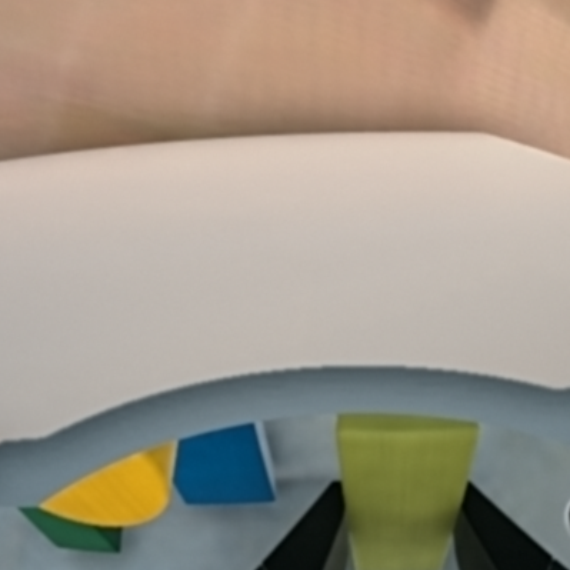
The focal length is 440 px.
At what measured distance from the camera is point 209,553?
0.13 metres

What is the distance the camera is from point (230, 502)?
0.426 feet

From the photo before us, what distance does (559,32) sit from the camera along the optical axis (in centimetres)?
7.2

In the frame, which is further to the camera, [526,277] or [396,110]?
[396,110]

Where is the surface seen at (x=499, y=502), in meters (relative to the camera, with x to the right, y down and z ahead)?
(0.065, 0.074, 0.118)

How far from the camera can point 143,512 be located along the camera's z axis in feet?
0.16

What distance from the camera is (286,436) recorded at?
13.5cm

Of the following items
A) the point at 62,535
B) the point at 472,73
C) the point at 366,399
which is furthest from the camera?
the point at 62,535

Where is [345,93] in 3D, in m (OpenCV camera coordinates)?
(0.011, -0.038, 0.081)

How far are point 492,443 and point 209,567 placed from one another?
0.10 m

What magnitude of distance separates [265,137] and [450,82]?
0.04 meters

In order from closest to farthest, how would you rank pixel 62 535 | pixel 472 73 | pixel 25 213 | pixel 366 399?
1. pixel 366 399
2. pixel 25 213
3. pixel 472 73
4. pixel 62 535

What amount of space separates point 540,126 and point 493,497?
4.57 inches

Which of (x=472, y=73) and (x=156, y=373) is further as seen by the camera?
(x=472, y=73)

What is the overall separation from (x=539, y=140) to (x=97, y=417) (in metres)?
0.10

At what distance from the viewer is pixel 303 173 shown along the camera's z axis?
0.162 feet

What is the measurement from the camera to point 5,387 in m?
0.02

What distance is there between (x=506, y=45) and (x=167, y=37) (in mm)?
72

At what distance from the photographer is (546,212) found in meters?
0.03

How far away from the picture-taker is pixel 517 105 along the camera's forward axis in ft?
0.27

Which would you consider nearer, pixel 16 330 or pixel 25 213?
pixel 16 330

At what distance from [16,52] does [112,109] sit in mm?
27

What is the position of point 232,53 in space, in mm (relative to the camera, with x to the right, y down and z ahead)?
(-12, -44, 77)
